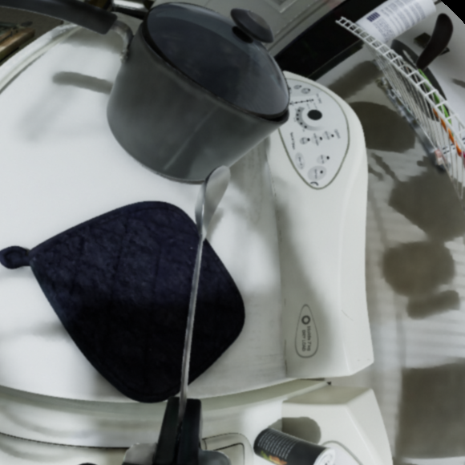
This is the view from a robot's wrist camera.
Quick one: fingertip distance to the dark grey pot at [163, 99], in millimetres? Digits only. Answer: 203
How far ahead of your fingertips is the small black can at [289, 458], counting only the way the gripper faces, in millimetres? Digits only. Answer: 33
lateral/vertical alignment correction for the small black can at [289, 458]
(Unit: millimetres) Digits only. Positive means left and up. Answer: -85, -144
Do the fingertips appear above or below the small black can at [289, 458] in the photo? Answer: above
